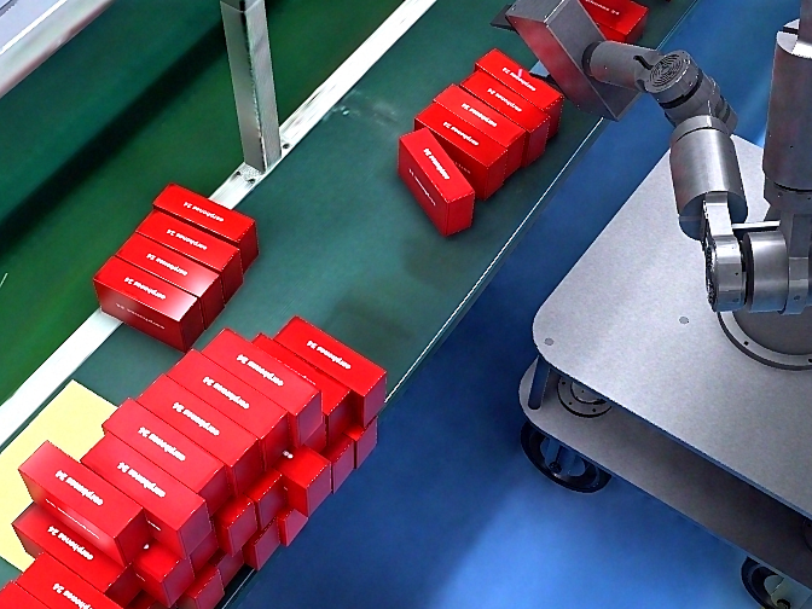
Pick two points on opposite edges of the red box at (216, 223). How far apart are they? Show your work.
Physical size ~ 13.6 cm
Endpoints: (166, 187), (258, 254)
Size in the image = sqrt((258 - 166)**2 + (254 - 187)**2) = 114 px
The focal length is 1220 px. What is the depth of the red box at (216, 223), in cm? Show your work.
Distance from the camera = focal length * physical size / size in the image = 1220 * 13.6 / 114 = 145.5 cm
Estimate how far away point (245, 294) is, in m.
1.482
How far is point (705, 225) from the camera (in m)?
1.099
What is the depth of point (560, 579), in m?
1.961
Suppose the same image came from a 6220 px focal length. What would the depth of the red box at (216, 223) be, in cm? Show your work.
Distance from the camera = focal length * physical size / size in the image = 6220 * 13.6 / 114 = 742.0 cm
